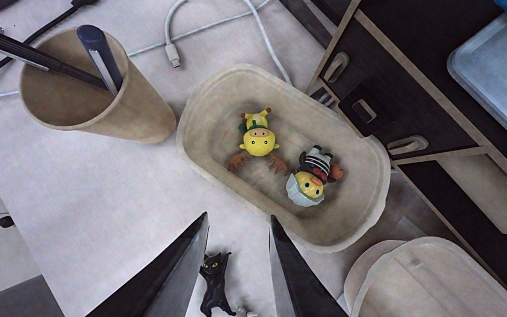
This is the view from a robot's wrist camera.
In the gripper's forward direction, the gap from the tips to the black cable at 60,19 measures twenty-one centimetres.
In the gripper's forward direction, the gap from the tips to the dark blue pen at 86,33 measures two centimetres.
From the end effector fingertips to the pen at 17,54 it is seventeen centimetres.
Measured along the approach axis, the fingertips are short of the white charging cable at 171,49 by seventeen centimetres.
